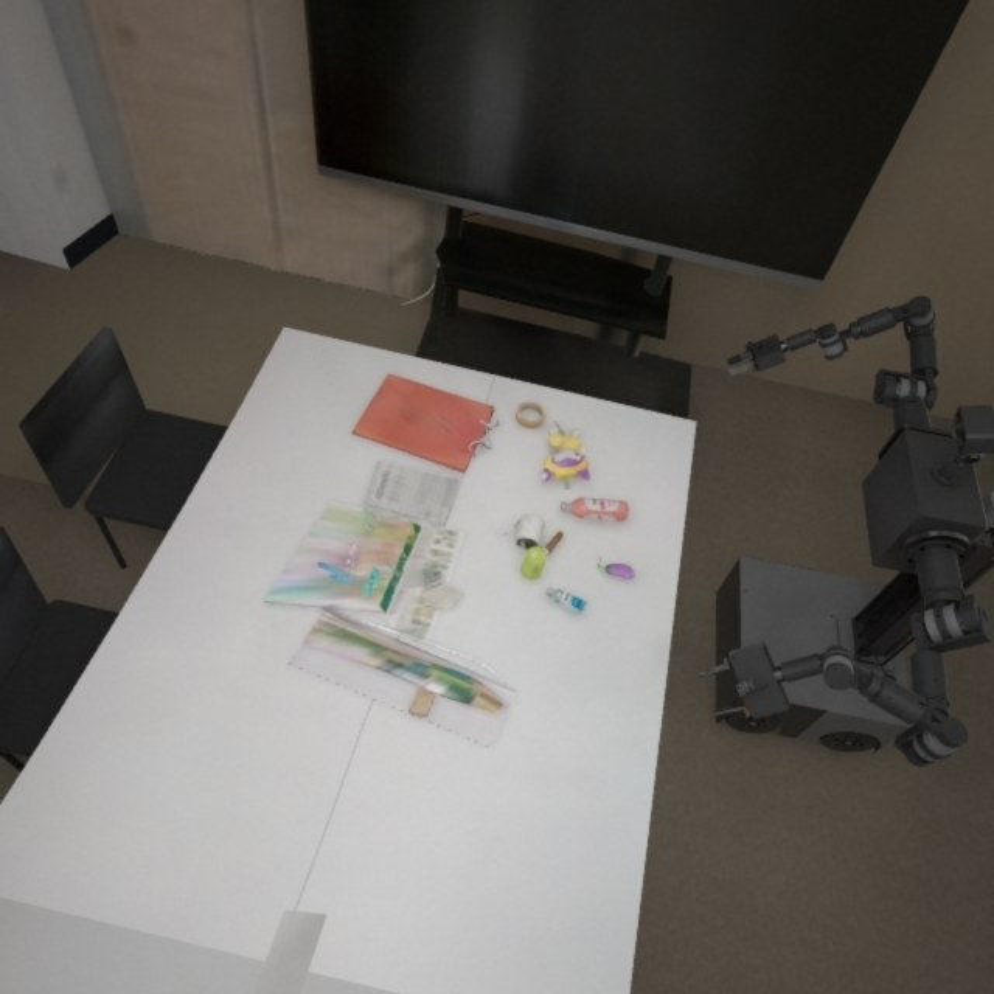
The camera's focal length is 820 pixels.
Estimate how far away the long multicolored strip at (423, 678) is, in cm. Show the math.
Actual span ≈ 56.5 cm
Edge pixels: (310, 631), (507, 713)
Span in pixels = √((507 - 310)² + (713 - 631)²) = 213 px
Distance from the camera = focal length × actual span / span in pixels = 820 × 56.5 / 213 = 217.5 cm
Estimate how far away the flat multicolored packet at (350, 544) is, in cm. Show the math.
Actual span ≈ 32.2 cm
Edge pixels: (325, 606), (367, 504)
Span in pixels = √((367 - 325)² + (606 - 504)²) = 110 px
Distance from the camera = focal length × actual span / span in pixels = 820 × 32.2 / 110 = 240.0 cm
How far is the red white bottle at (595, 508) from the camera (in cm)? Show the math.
Actual span ≈ 17.6 cm
Edge pixels: (570, 507), (628, 511)
Span in pixels = √((628 - 570)² + (511 - 507)²) = 58 px
Distance from the camera = focal length × actual span / span in pixels = 820 × 17.6 / 58 = 248.8 cm
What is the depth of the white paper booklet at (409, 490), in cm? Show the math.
Actual span ≈ 25.0 cm
Edge pixels: (371, 481), (450, 501)
Span in pixels = √((450 - 371)² + (501 - 481)²) = 81 px
Distance from the camera = focal length × actual span / span in pixels = 820 × 25.0 / 81 = 253.1 cm
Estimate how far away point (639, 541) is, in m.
2.48
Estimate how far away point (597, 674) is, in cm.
221.7
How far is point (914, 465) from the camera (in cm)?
211.7
